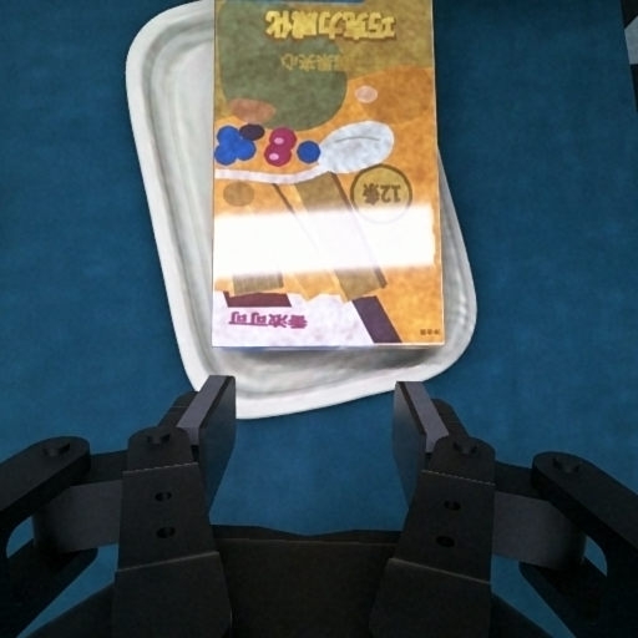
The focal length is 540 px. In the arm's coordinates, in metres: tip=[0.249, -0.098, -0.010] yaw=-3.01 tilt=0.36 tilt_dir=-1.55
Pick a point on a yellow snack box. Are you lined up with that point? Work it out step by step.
Yellow snack box: pixel (312, 119)
Spot straight below the gripper: (308, 403)
Offset right in the image ≈ -0.004 m
Offset up in the image ≈ 0.110 m
Image right, in the arm's axes = (cos(yaw), sin(yaw)) = (cos(-3.01), sin(-3.01)) = (-0.991, -0.131)
Image up, in the arm's axes = (-sin(yaw), cos(yaw)) = (0.131, -0.991)
Move = offset right × image right + offset up × image up = -0.004 × (-0.991, -0.131) + 0.110 × (0.131, -0.991) = (0.018, -0.108) m
Target = tip + move = (0.249, -0.098) + (0.018, -0.108) = (0.267, -0.206) m
Distance to move = √(0.018² + (-0.108)²) = 0.109 m
Lined up (within 0.02 m)? 0.109 ≥ 0.02, so no
